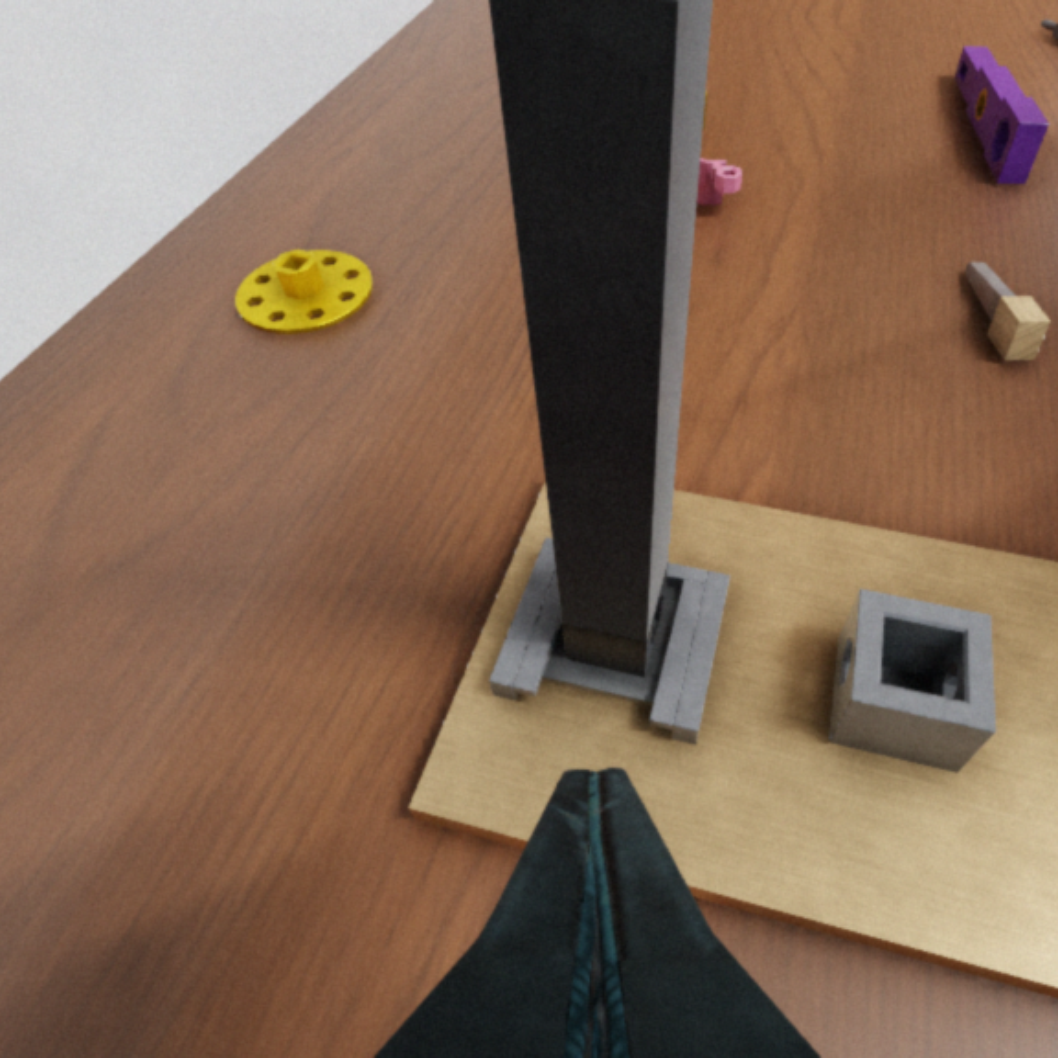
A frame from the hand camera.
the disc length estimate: 69 mm
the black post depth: 114 mm
